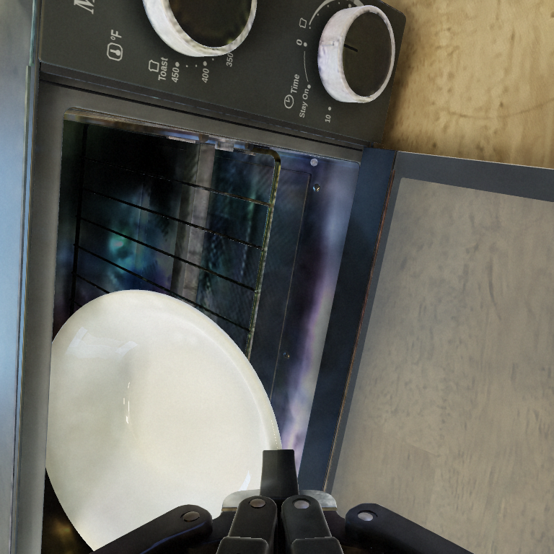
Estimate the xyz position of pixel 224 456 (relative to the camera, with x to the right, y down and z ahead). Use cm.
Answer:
(-2.5, 8.8, 23.9)

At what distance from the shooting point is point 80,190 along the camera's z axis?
0.378 metres

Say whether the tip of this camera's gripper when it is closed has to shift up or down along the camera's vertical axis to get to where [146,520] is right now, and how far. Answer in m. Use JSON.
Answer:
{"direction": "down", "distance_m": 0.044}

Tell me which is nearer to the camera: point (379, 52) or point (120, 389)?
point (379, 52)

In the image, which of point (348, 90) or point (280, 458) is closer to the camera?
point (280, 458)

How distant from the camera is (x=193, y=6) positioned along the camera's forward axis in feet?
0.559

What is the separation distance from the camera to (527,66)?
0.251 metres

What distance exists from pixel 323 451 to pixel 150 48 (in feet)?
0.805

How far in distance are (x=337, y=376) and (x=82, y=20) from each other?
0.223 meters

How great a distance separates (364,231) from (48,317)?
0.557 ft

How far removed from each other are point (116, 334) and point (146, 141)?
229 mm

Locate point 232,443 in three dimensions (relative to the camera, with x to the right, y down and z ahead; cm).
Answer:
(-2.1, 8.0, 23.6)

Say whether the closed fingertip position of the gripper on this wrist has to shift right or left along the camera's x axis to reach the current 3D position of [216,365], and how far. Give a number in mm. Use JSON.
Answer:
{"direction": "left", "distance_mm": 30}

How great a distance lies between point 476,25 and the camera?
10.46 inches

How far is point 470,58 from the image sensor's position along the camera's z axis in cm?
26.9

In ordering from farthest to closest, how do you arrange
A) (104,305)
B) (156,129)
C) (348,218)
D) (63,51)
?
(348,218) > (156,129) > (104,305) > (63,51)

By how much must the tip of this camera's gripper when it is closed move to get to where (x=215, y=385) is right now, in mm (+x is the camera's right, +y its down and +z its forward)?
(-31, -25, 47)

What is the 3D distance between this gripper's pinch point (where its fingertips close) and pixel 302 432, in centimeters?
14.5

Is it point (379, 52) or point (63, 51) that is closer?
point (63, 51)

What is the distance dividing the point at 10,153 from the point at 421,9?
0.237 meters

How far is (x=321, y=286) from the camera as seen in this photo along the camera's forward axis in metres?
0.312

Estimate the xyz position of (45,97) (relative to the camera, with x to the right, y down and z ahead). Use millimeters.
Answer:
(-80, -62, 169)

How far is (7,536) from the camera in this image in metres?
0.209

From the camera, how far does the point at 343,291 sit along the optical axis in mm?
293

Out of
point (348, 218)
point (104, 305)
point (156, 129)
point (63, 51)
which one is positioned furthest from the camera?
point (348, 218)

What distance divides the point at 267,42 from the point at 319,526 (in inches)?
7.46

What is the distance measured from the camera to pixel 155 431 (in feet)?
0.840
